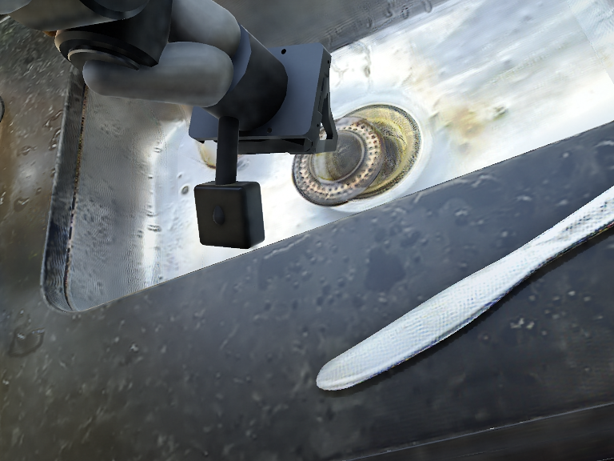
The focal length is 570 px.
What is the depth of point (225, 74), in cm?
33.9
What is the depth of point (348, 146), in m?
0.50
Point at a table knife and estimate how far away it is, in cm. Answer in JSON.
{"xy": [379, 351], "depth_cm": 27.1}
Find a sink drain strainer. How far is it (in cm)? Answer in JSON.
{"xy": [340, 186], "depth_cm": 48.8}
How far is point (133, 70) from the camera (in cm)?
31.6
